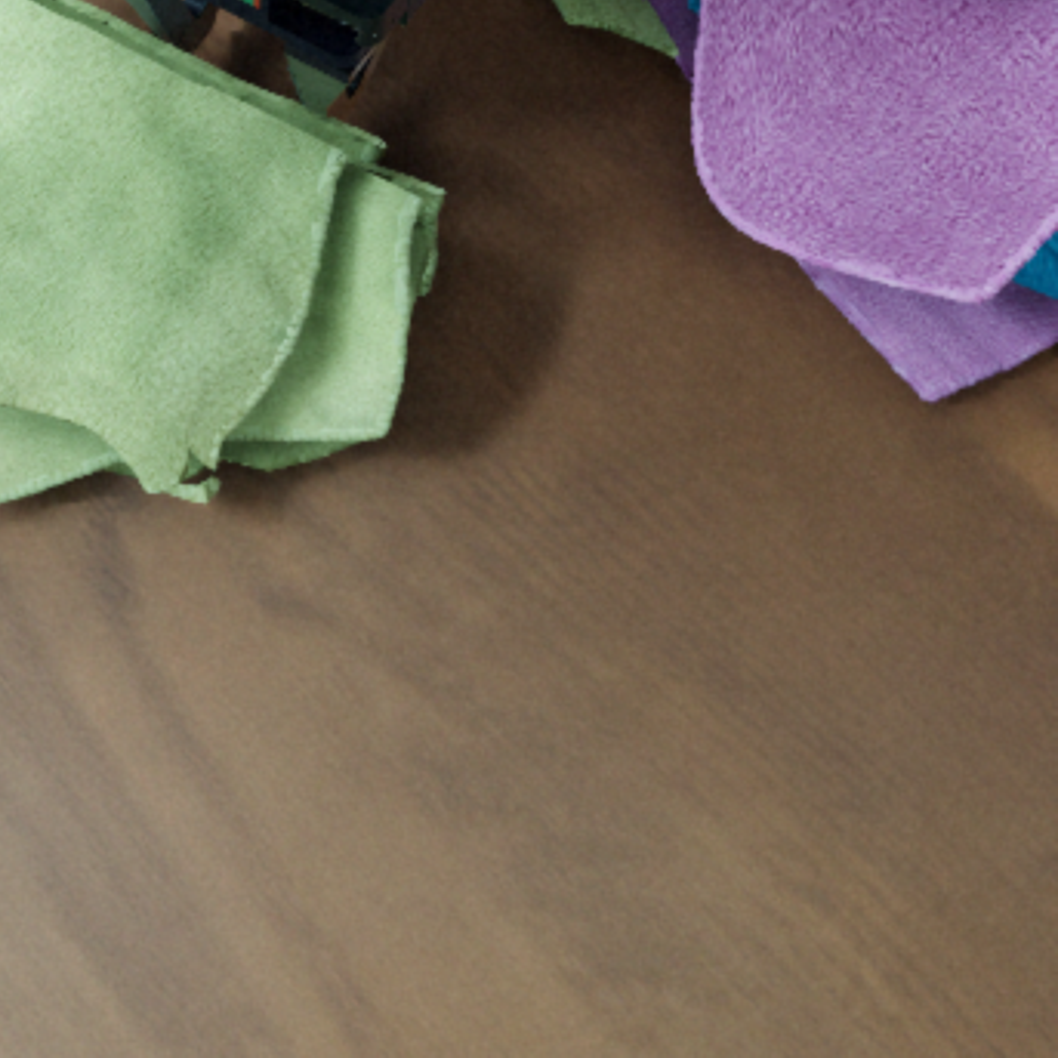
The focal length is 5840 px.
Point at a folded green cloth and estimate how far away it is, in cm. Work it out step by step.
Location: (266, 279)
Edges: (15, 499), (218, 68)
Size in pixels = √((218 − 15)² + (499 − 68)²) = 476 px
Physical size ≈ 13.4 cm
Depth = focal length × physical size ÷ size in pixels = 5840 × 13.4 ÷ 476 = 164.4 cm
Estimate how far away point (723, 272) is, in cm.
161.0
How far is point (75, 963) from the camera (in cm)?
155.7
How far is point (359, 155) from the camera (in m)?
1.614
